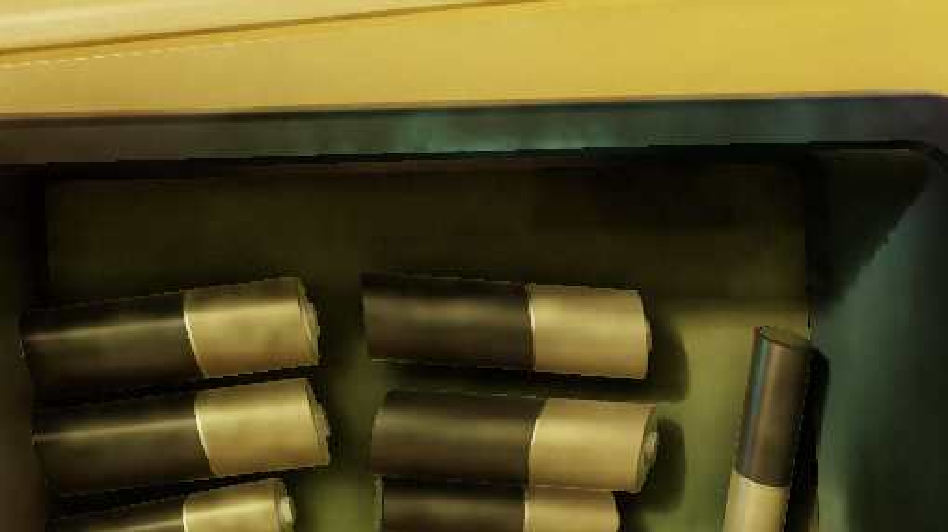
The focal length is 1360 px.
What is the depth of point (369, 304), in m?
0.232
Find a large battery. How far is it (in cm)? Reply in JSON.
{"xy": [442, 436], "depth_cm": 23.3}
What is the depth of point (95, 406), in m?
0.238
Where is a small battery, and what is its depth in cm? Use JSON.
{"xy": [230, 521], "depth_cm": 23.8}
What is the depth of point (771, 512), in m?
0.236
